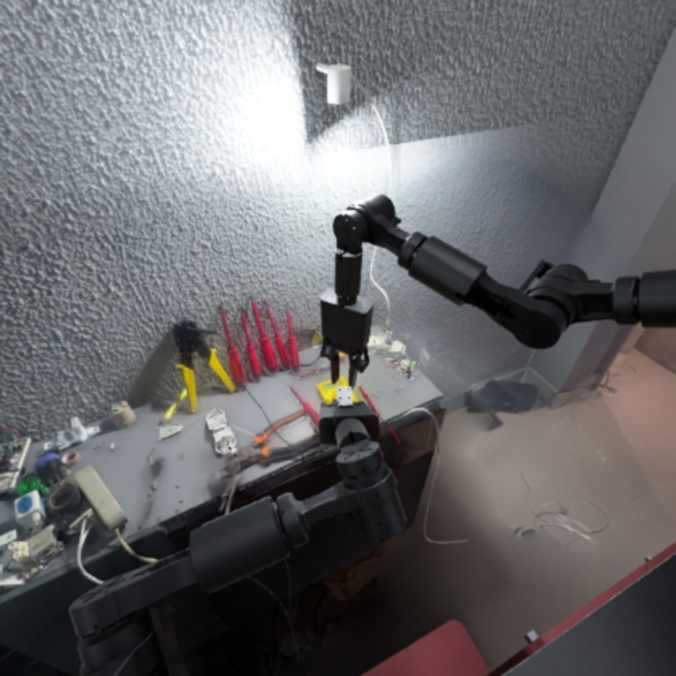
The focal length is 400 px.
the long beige plastic housing at (89,484) observed depth (centimeters) ... 72.6
the point at (609,228) or the point at (333,453) in front ... point at (333,453)
further back: the point at (251,8) or the point at (675,115) ... point at (675,115)
the point at (224,424) distance from lens (centimeters) ... 85.7
distance camera to the point at (528,34) (centimeters) ... 85.1
depth reading for the point at (537,39) (centimeters) ... 86.8
